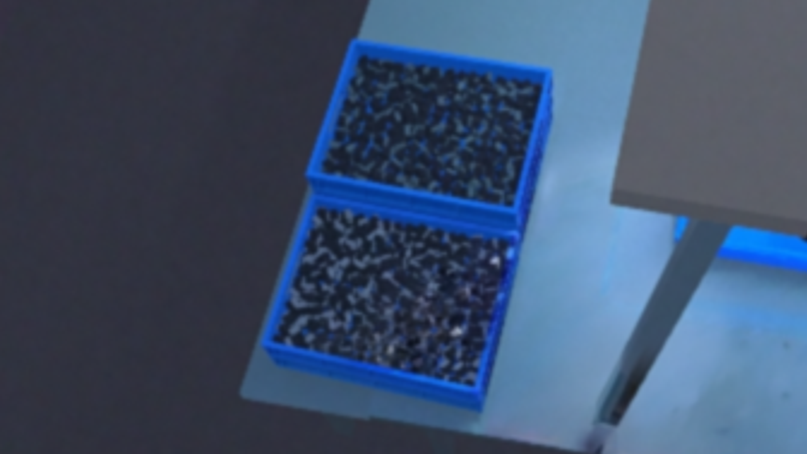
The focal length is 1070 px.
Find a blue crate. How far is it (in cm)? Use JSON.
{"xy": [476, 392], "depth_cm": 182.0}
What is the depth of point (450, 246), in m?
1.968
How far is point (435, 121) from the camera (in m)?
2.034
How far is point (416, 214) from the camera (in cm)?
198.4
